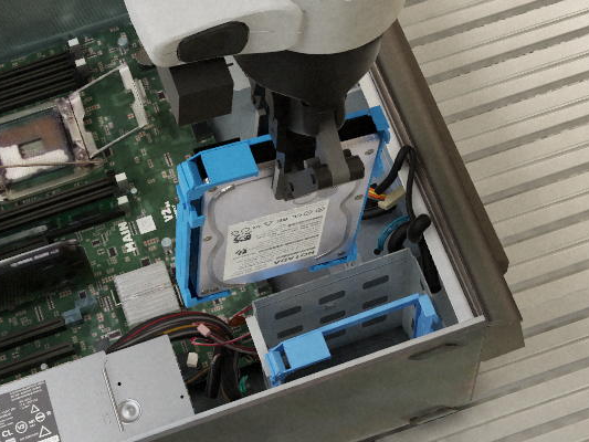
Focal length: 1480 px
Input: Do you think the blue drive caddy @ (308, 347) or the spot at (59, 1) is closer to the camera?
Output: The blue drive caddy @ (308, 347)
Input: What's the distance between the spot at (40, 129) and the blue drive caddy @ (308, 347)?
Output: 356 mm
Input: Along the viewing direction, how far away is the cable @ (414, 227)?
Output: 996 mm
